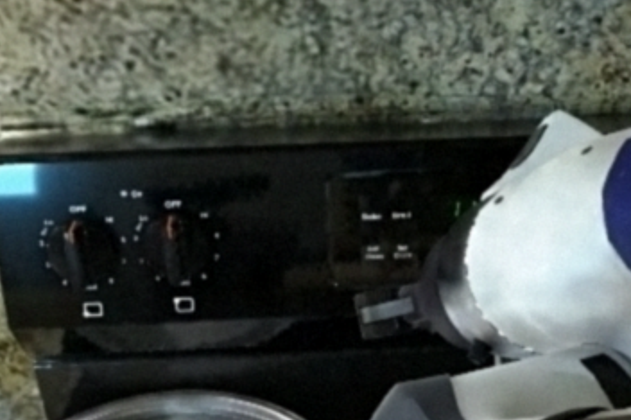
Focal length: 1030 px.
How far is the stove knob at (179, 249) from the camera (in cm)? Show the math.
Actual size: about 5.0 cm
Endpoints: (152, 221), (199, 269)
Size in the image = sqrt((199 - 152)^2 + (269 - 221)^2) = 67 px
Distance from the camera = focal length * actual size / size in the image = 1030 * 5.0 / 67 = 76.9 cm
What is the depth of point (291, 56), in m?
0.800
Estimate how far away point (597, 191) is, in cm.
37.7
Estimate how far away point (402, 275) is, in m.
0.816
